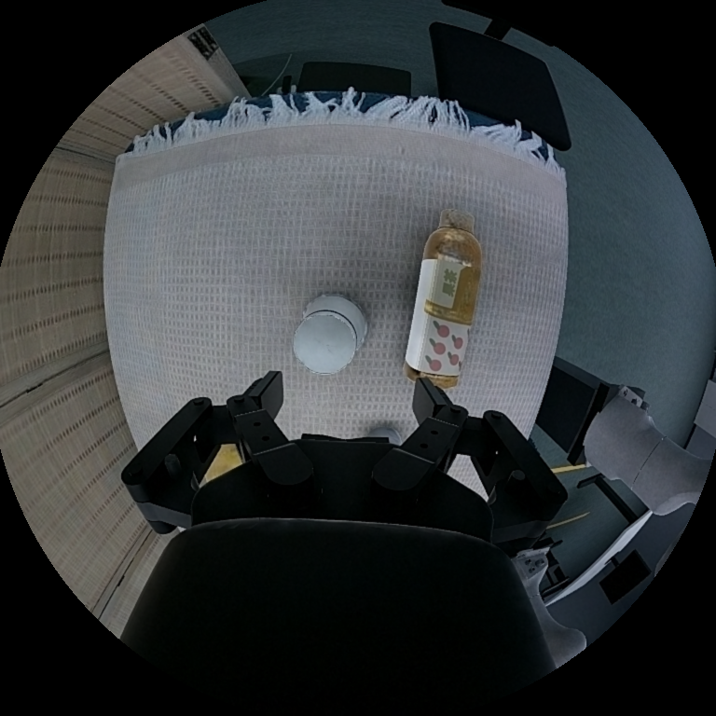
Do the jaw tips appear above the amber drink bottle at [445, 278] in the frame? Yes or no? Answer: No
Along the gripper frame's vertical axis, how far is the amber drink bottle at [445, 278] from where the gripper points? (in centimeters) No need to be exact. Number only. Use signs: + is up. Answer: 7
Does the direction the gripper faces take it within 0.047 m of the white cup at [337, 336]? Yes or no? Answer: Yes
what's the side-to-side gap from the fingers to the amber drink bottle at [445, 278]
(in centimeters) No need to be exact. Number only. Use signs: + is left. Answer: -8
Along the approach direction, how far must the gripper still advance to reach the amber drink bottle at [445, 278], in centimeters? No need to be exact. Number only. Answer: 8
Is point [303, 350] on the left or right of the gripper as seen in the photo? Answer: left
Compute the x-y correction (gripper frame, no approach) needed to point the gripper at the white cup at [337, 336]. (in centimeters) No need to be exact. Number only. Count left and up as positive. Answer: 1, 2
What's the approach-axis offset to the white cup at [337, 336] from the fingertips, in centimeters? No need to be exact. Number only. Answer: 6
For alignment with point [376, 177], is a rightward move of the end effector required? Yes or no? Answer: Yes
